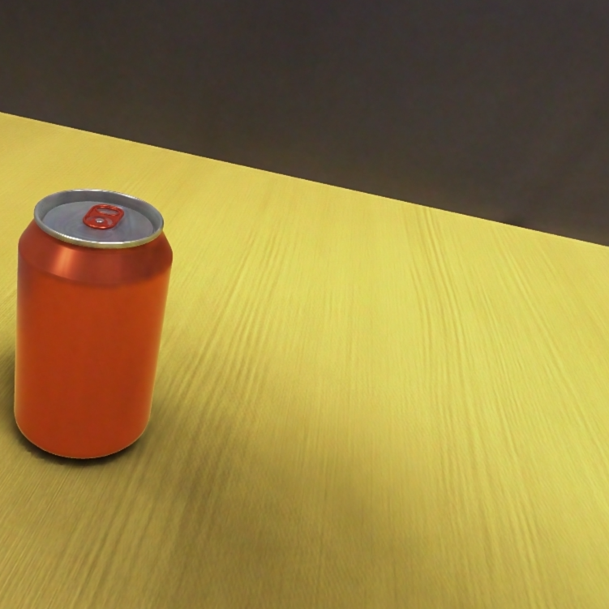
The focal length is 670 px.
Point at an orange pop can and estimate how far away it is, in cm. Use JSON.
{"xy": [68, 302], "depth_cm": 26.6}
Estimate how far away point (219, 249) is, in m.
0.54
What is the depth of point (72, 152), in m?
0.68
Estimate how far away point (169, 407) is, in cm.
35.8
